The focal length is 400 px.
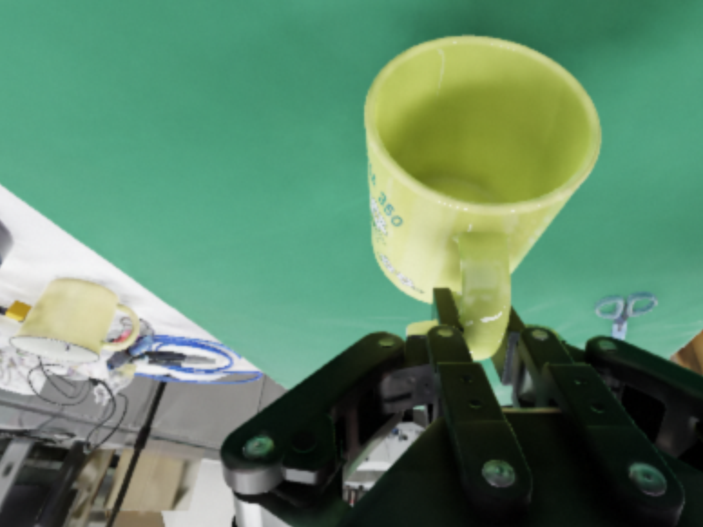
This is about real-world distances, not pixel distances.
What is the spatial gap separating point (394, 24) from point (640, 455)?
0.706ft

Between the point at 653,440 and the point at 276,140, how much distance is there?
10.52 inches

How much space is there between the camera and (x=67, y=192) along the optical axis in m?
0.371

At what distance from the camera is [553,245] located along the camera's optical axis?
359mm

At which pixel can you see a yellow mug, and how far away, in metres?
(57, 306), 0.539 metres

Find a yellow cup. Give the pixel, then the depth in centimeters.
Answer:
(466, 125), 20.0 centimeters

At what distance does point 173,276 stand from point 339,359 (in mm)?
425

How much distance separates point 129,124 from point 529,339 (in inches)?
11.71

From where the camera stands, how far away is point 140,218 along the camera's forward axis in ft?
1.287

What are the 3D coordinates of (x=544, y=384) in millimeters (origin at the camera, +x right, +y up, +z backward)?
(50, -31, -99)

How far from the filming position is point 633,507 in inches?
2.45

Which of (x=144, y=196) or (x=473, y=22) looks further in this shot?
(x=144, y=196)

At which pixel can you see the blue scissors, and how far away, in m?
(622, 321), 0.472 m

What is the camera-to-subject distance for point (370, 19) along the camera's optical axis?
0.682 feet

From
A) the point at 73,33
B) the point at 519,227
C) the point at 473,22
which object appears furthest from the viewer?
the point at 73,33

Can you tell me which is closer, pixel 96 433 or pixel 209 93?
pixel 209 93

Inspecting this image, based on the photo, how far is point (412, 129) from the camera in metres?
0.197

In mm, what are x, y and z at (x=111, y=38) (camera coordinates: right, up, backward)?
(-134, 128, -241)

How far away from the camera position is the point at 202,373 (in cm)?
90.4

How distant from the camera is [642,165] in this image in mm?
268
